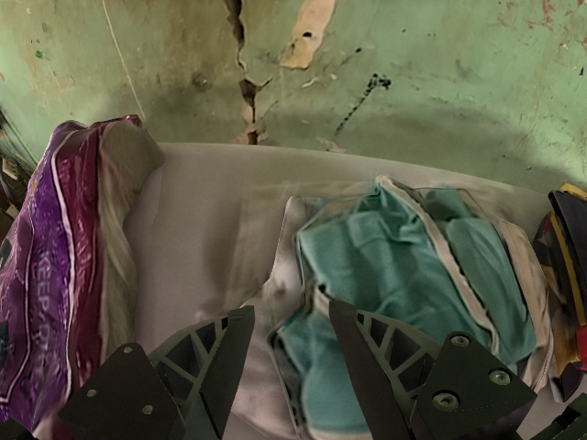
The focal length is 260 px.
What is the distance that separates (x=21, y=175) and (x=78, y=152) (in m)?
0.820

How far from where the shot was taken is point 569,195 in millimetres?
153

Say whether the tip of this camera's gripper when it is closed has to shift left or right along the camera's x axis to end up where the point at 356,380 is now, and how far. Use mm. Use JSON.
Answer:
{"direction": "right", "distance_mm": 22}

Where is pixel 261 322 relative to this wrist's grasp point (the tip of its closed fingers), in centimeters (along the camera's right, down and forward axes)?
(-1.7, 0.9, 1.8)

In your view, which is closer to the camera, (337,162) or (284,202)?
(284,202)

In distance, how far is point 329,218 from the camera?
16.4cm

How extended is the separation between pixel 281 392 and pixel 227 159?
20.9 cm

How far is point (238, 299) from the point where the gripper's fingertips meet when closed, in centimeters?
6.4

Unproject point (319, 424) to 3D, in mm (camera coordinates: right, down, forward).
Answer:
(13, 98, 97)

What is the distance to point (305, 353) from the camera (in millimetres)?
118

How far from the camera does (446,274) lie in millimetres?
138

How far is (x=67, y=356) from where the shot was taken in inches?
3.59

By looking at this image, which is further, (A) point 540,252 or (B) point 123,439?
(A) point 540,252

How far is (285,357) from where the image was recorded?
0.117 m

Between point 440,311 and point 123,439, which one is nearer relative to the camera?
point 123,439

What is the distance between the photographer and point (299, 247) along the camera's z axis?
15.2 centimetres

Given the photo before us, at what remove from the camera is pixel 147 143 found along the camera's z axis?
0.217m

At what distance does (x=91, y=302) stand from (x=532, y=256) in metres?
0.308

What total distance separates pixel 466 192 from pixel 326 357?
0.170m

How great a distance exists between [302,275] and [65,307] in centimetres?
15.4

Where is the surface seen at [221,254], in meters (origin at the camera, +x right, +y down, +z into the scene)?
(-0.054, 0.026, 0.187)

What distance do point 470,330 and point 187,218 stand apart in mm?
222

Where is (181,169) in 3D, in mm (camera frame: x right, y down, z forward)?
(-113, -51, 242)

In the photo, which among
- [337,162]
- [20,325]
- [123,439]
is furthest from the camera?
[337,162]

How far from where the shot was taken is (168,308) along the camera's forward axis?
162mm

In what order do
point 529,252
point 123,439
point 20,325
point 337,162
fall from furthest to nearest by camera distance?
point 337,162 → point 529,252 → point 20,325 → point 123,439

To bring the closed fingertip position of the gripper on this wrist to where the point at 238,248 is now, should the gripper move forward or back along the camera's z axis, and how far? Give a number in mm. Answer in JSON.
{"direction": "forward", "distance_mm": 75}
